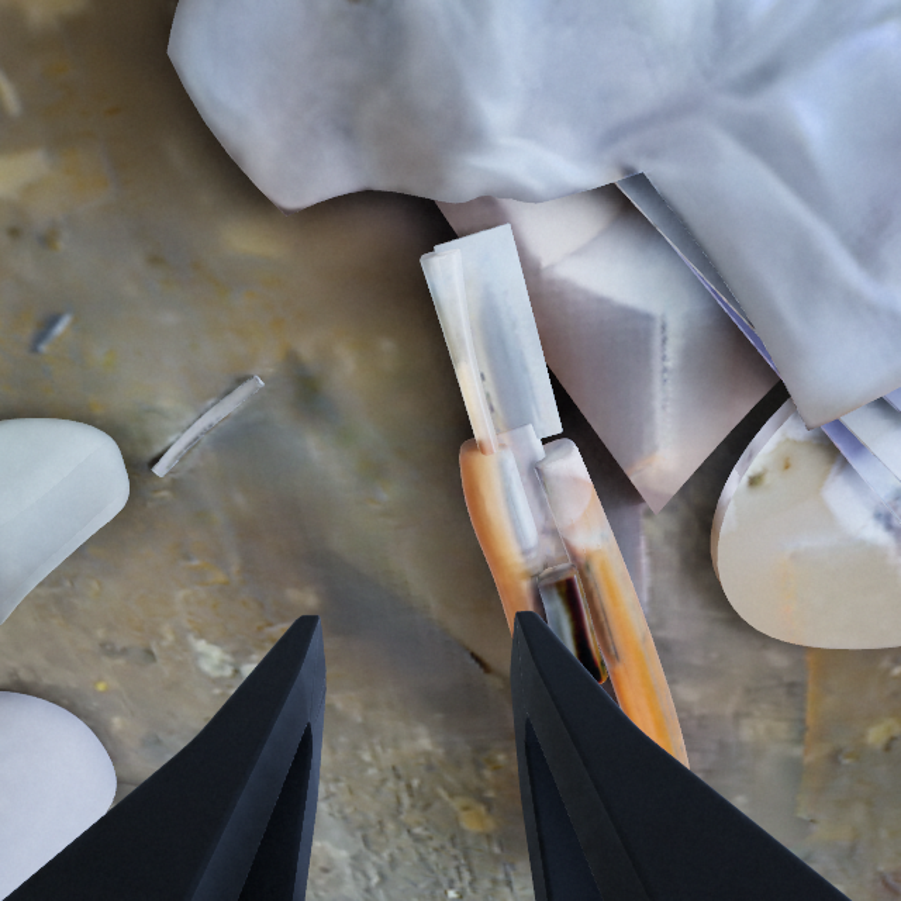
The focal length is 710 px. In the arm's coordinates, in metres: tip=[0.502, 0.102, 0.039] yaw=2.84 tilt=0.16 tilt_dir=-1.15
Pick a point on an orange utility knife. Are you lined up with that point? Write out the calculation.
Orange utility knife: at (535, 565)
Spot straight below the gripper: (448, 458)
Offset right in the picture ≈ 0.022 m
Offset up in the picture ≈ -0.019 m
Picture right, in the arm's axes = (cos(yaw), sin(yaw)) = (cos(2.84), sin(2.84)) = (-0.955, 0.297)
Picture up, in the arm's axes = (-sin(yaw), cos(yaw)) = (-0.297, -0.955)
Move = offset right × picture right + offset up × picture up = 0.022 × (-0.955, 0.297) + (-0.019) × (-0.297, -0.955) = (-0.015, 0.025) m
Target = tip + move = (0.502, 0.102) + (-0.015, 0.025) = (0.487, 0.127) m
Distance to move = √((-0.015)² + 0.025²) = 0.029 m
Lined up (within 0.02 m)? 0.029 ≥ 0.02, so no
